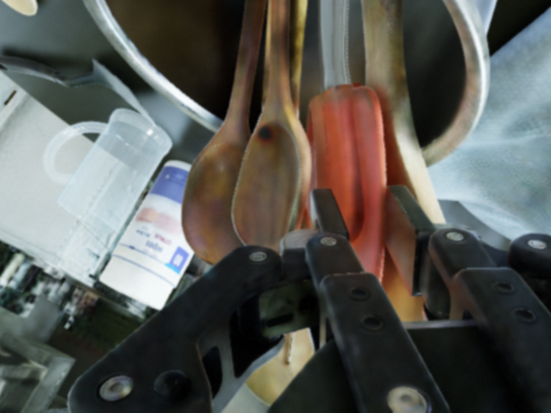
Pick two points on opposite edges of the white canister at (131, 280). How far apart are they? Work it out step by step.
Actual span: about 10.0 cm
Edges: (105, 267), (167, 298)
Span in pixels = sqrt((167 - 105)^2 + (298 - 267)^2) = 69 px
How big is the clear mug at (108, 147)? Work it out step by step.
Actual span: about 16.8 cm
Edges: (67, 211), (132, 110)
Span in pixels = sqrt((132 - 67)^2 + (211 - 110)^2) = 120 px
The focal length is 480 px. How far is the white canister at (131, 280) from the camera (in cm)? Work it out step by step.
Depth = focal length * actual span / span in pixels = 480 * 10.0 / 69 = 69.6 cm
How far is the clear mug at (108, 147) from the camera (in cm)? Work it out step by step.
Depth = focal length * actual span / span in pixels = 480 * 16.8 / 120 = 67.2 cm
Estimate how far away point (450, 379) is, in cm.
8.1
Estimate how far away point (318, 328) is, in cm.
12.5
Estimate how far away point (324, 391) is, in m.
0.079
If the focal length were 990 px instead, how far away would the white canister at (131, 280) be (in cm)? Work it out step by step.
Depth = focal length * actual span / span in pixels = 990 * 10.0 / 69 = 143.5 cm
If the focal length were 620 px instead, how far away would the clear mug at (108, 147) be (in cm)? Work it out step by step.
Depth = focal length * actual span / span in pixels = 620 * 16.8 / 120 = 86.8 cm
